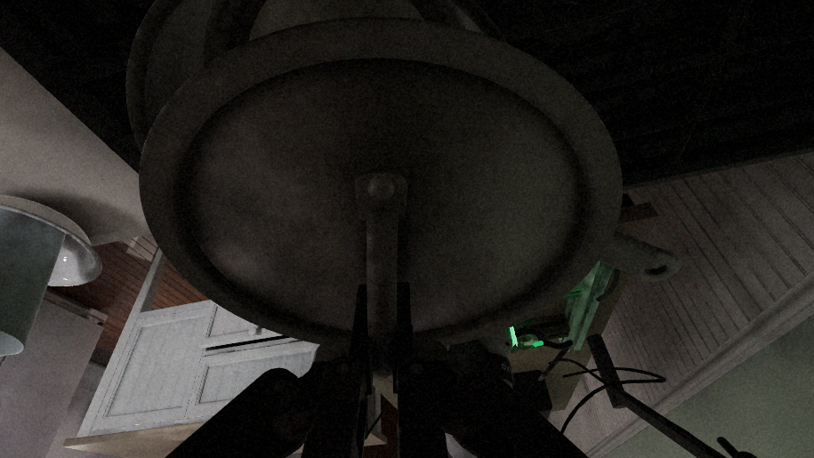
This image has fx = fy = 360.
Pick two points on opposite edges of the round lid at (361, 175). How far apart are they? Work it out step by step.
Actual span: about 17.7 cm
Opposite edges: (171, 96), (589, 271)
Span in the image = sqrt((589 - 171)^2 + (271 - 96)^2) = 453 px
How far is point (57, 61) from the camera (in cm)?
23.5
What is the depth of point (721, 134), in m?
0.35
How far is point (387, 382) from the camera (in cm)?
104.5
